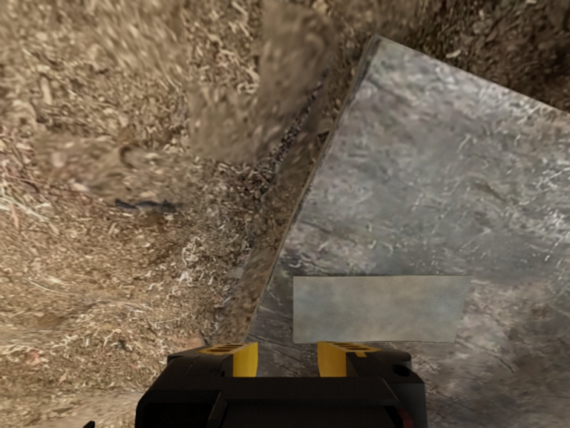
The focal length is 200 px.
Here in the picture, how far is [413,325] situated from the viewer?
17.5 cm

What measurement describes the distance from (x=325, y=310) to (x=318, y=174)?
0.12 meters

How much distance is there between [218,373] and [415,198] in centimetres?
15.8

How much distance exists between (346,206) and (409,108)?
0.08 metres

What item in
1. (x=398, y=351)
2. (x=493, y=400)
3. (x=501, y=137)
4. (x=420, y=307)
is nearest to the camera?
(x=398, y=351)

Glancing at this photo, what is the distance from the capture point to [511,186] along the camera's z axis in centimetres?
14.4

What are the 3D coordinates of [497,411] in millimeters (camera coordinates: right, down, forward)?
(224, 207, 207)

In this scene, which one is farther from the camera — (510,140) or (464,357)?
(464,357)

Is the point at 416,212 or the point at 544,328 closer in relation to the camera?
the point at 416,212

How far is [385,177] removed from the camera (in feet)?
0.47

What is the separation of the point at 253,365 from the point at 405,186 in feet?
0.51

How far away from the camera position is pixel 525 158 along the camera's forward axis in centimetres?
13.9

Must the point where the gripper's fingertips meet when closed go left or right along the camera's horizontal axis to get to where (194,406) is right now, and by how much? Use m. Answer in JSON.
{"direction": "left", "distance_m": 0.028}

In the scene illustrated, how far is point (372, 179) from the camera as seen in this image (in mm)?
143

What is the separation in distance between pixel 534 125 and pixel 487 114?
3.5cm

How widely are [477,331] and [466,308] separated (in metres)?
0.03

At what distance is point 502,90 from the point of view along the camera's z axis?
0.13 metres

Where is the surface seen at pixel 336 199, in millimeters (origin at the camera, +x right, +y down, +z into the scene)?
(39, -11, 147)

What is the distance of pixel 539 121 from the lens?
0.13m

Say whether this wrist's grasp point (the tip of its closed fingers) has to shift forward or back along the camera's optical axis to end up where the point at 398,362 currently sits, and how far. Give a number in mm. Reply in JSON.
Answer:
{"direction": "back", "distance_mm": 58}

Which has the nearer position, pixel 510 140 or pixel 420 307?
pixel 510 140

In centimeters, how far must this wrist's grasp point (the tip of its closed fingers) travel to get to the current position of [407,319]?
11.3

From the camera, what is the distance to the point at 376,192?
0.478ft

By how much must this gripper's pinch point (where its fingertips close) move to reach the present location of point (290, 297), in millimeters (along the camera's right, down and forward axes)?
(3, -21, 39)

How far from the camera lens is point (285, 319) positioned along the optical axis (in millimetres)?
176

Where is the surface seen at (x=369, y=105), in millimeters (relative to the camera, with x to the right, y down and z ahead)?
(56, -71, 130)

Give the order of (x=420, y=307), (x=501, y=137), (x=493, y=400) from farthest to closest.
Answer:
(x=493, y=400) → (x=420, y=307) → (x=501, y=137)
